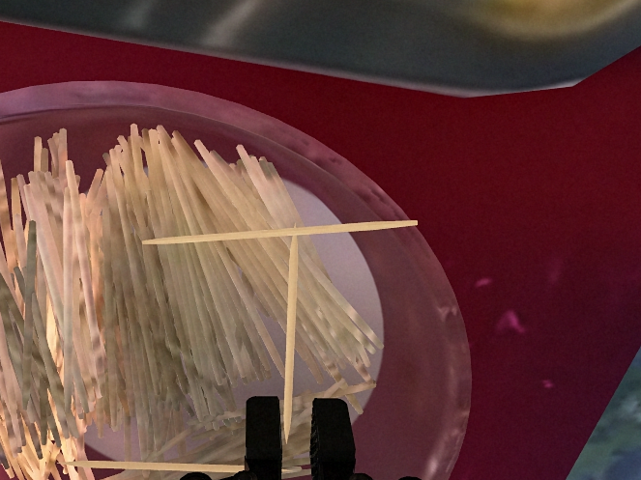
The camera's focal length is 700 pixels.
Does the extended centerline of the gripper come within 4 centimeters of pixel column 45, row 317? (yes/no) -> no
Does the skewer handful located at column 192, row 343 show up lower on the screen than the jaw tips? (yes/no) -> no
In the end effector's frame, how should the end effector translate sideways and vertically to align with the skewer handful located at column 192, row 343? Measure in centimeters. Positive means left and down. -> (+2.5, -1.5)
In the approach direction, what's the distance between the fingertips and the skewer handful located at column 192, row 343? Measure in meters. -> 0.013
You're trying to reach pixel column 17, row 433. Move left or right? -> left
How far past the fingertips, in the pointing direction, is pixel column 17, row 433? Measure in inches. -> 0.2
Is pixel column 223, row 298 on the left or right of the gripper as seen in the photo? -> left
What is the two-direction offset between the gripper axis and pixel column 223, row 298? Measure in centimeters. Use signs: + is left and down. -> (+1.8, -2.7)
